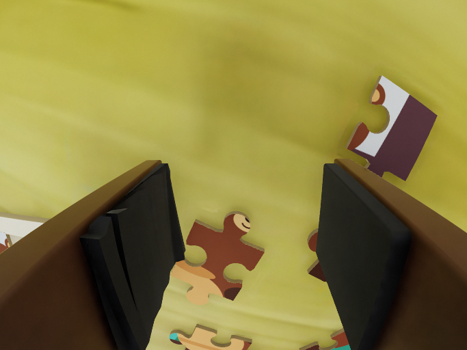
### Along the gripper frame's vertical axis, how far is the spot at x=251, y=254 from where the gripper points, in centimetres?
Shift 3.1 centimetres down.

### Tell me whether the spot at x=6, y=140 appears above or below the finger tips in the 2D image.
The spot at x=6, y=140 appears above the finger tips in the 2D image.

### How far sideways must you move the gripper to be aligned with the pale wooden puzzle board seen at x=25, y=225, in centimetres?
Probably 10.7 centimetres to the left.

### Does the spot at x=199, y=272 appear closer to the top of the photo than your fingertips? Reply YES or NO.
NO.

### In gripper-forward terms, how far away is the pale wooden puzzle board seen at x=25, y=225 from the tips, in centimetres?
It's 2.3 centimetres.

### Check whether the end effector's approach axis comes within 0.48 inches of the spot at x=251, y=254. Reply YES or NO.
NO

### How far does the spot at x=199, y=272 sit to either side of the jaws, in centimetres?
I'd say 2.0 centimetres to the left.

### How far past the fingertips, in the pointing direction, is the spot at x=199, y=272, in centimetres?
Still 2.6 centimetres.

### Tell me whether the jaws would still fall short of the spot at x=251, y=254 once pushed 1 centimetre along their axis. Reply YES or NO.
YES

